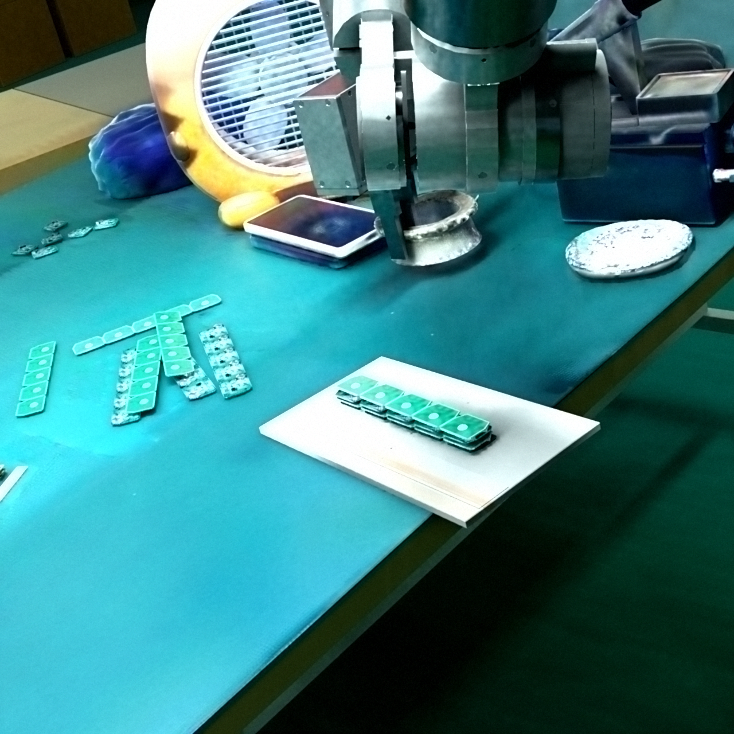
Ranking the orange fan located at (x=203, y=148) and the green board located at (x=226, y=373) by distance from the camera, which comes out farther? the orange fan
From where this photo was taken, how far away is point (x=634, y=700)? 1.57 m
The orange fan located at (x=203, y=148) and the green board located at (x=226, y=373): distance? 0.37 m
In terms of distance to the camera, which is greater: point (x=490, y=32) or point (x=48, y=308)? point (x=48, y=308)
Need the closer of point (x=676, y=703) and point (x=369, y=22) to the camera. point (x=369, y=22)
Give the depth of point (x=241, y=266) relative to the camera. 1.21 m
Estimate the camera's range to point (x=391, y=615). 1.84 m
